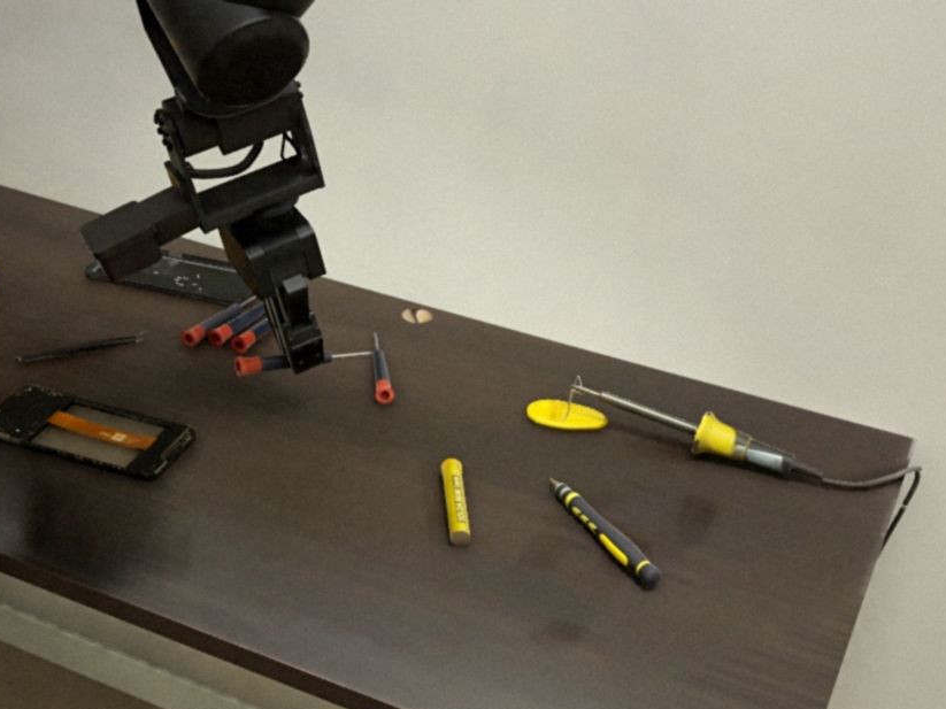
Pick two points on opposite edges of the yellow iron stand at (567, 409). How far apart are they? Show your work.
Physical span ≈ 5.8 cm
Edge pixels: (527, 409), (593, 409)
Apparent span = 593 − 527 = 66 px
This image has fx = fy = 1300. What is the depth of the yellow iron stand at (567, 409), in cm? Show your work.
Depth = focal length × physical span / apparent span = 1300 × 5.8 / 66 = 114.2 cm
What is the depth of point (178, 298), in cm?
123.3
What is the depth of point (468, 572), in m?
0.927
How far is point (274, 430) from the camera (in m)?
1.059
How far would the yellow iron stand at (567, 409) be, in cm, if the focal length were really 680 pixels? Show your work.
Depth = focal length × physical span / apparent span = 680 × 5.8 / 66 = 59.8 cm
